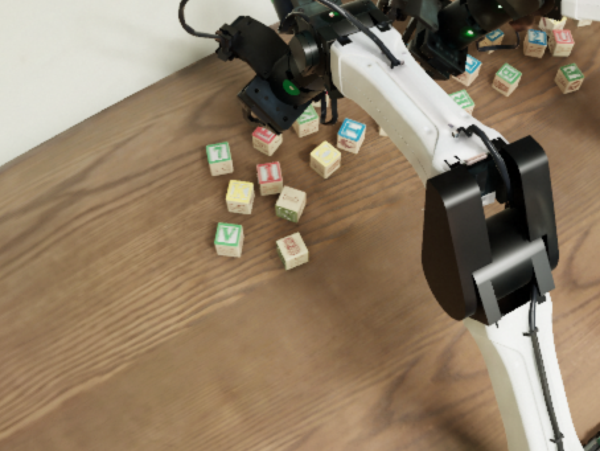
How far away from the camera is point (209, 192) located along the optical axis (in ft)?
2.968

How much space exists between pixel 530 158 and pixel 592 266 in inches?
17.48

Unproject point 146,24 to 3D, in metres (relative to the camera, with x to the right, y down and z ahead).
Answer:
(-0.208, -0.264, 0.885)

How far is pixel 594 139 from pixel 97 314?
0.724 metres

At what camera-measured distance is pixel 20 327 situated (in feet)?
2.685

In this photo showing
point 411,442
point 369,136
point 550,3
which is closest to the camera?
point 550,3

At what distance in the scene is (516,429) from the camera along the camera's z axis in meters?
0.561

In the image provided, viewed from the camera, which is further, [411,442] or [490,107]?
[490,107]

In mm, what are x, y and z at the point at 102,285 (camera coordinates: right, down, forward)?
(-247, 76, 845)

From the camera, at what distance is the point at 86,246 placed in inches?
34.21

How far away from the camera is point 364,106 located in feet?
1.941

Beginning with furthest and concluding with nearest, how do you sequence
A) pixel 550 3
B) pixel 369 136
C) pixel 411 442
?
pixel 369 136, pixel 411 442, pixel 550 3

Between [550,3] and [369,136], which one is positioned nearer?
[550,3]

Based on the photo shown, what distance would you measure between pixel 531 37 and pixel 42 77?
2.331 ft

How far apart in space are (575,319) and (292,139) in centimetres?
44.3

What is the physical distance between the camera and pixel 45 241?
0.872m

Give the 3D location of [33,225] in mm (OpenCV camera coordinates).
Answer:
(-355, 4, 883)

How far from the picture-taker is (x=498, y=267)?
502 millimetres

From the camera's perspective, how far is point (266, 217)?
2.912ft

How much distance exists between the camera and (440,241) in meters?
0.495

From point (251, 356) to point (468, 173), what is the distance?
0.421 meters

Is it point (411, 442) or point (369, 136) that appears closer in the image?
point (411, 442)

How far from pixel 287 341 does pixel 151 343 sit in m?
0.162
